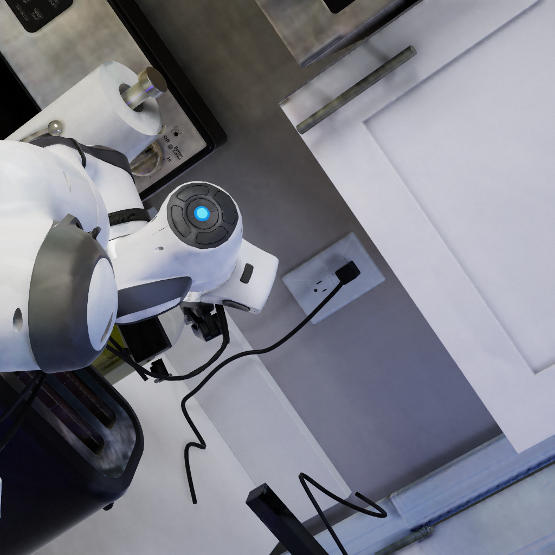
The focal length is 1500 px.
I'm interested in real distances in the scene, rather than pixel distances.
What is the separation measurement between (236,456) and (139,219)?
0.71m

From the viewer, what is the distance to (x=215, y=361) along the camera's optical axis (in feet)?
6.79

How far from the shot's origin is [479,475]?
2.00m

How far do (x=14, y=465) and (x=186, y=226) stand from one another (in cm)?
31.0

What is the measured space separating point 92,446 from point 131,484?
0.33m

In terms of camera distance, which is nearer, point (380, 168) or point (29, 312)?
point (29, 312)

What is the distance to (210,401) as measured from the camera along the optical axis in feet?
6.86

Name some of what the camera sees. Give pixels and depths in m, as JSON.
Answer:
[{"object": "paper towel roll", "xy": [138, 93], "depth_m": 1.732}]

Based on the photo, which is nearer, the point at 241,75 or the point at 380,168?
the point at 380,168

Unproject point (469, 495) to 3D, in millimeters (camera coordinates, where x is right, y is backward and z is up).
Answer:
(258, -2015, -293)

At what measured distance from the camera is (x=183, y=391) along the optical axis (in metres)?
2.08

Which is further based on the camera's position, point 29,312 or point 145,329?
point 145,329

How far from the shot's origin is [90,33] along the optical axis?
1896 mm

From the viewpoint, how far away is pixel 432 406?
2.01 metres

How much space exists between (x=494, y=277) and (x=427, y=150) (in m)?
0.15

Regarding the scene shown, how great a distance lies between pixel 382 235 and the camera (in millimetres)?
1601

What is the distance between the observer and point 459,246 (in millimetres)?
1582

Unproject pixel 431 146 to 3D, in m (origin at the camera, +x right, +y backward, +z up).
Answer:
(0.161, -1.560, 0.137)
